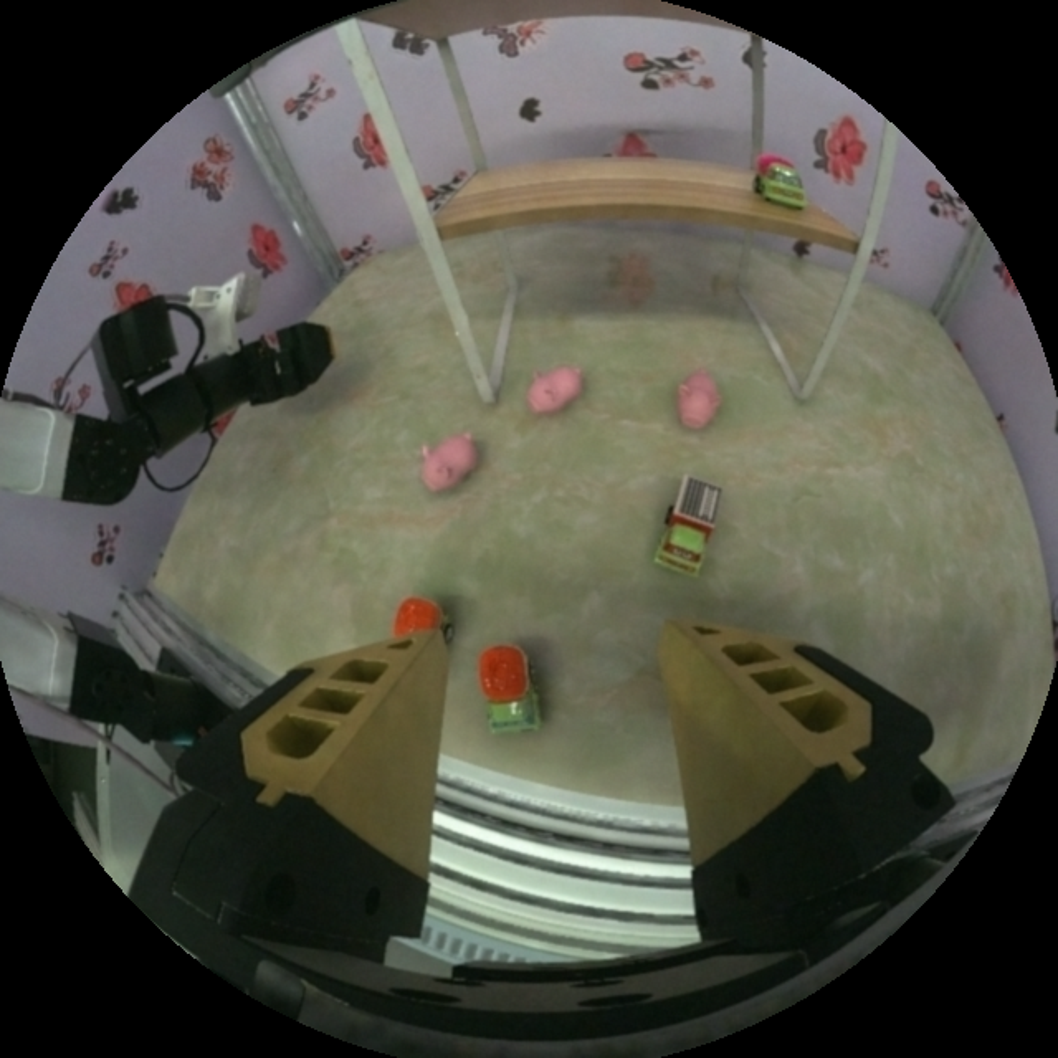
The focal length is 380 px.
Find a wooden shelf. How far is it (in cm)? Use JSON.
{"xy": [495, 195], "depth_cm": 18.6}
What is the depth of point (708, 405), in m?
0.25
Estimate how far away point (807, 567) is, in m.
0.21
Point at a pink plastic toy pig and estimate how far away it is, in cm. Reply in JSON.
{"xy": [447, 471], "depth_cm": 25.5}
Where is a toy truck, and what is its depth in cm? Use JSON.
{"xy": [513, 703], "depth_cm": 17.9}
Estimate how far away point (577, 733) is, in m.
0.19
